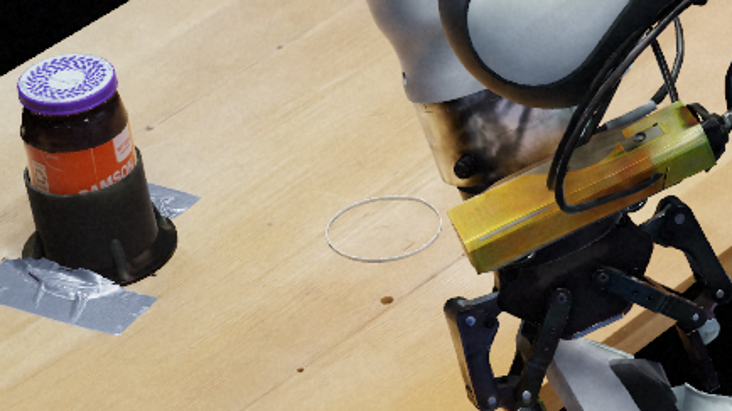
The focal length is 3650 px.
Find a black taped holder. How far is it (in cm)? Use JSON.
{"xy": [122, 253], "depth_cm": 244.3}
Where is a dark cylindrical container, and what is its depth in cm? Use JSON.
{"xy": [71, 142], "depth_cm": 239.6}
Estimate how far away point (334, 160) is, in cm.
255.4
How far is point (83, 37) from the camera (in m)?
2.724
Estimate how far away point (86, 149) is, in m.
2.400
